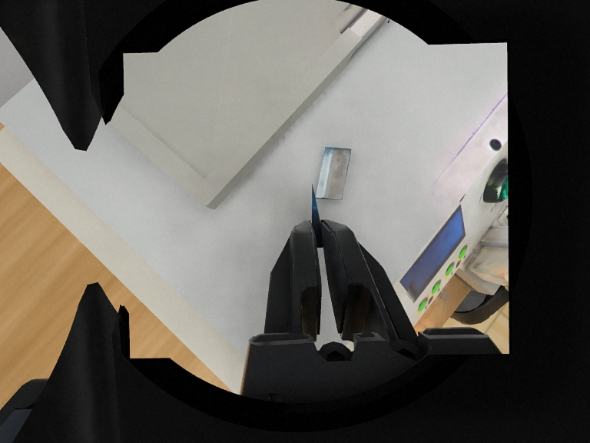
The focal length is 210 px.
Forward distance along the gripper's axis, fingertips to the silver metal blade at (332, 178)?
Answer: About 4.7 cm
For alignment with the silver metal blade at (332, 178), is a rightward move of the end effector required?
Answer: Yep
